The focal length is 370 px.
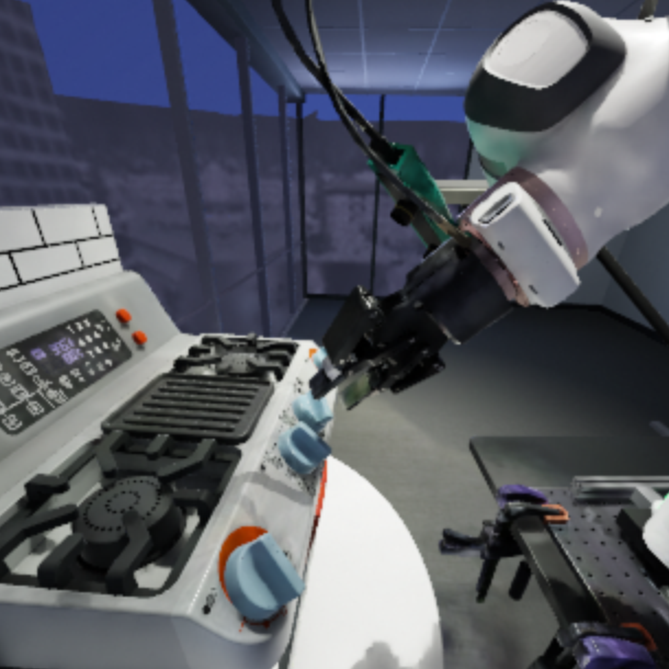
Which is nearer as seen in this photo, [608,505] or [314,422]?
[314,422]

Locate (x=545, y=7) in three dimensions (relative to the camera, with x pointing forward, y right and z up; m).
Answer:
(0.291, 0.143, 0.205)

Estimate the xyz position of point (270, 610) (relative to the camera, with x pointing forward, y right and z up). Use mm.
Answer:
(168, -33, -150)

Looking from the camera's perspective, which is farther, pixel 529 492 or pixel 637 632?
pixel 529 492

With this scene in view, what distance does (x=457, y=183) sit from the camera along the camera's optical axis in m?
0.739

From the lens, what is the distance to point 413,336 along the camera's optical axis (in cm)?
30.0

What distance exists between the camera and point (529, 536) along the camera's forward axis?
1.611 ft

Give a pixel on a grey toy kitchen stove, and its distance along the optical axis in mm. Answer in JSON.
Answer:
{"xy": [36, 444], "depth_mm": 272}

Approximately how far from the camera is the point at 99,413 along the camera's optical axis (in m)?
0.318

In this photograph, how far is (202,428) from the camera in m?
0.290

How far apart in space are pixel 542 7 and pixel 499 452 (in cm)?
63.3

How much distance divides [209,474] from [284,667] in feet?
0.861

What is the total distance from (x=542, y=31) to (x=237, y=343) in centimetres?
40.0

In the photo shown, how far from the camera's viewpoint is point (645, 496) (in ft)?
1.670

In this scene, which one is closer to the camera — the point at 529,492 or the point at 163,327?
the point at 163,327

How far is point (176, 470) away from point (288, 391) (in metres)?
0.143

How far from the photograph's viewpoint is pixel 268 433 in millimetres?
292

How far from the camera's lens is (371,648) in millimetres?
416
